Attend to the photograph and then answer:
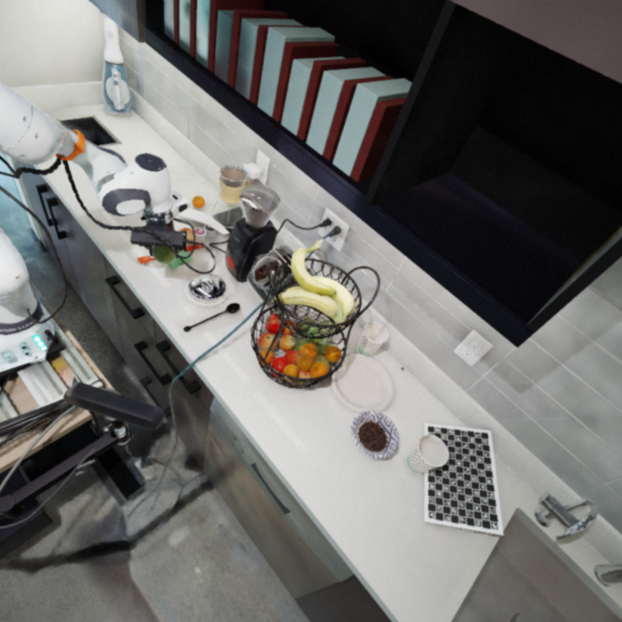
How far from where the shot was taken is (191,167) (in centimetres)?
187.1

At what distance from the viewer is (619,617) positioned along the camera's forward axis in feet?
3.542

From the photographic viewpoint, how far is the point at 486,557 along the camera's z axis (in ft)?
3.469

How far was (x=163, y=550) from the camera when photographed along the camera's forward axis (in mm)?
1595

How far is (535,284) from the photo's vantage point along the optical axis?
2.525 feet

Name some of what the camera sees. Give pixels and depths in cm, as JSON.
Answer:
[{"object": "large white plate", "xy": [371, 383], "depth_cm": 132.5}, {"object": "checkerboard sheet", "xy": [466, 498], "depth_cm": 110.2}]

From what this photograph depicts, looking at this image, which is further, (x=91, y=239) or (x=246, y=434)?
(x=91, y=239)

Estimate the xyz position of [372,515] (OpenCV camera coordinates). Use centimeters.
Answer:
(16.5, 55.4, 105.3)

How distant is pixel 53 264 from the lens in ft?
7.757

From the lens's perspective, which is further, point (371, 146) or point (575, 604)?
point (575, 604)

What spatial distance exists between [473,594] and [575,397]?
2.306 ft

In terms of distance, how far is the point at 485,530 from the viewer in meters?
1.042

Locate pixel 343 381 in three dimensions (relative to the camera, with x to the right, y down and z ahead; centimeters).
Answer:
(10.7, 23.6, 130.4)

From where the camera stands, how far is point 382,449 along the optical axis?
46.51 inches

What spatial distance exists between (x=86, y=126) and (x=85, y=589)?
2.053m

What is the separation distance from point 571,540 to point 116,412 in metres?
1.300

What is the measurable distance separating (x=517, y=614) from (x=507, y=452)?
48.6 cm
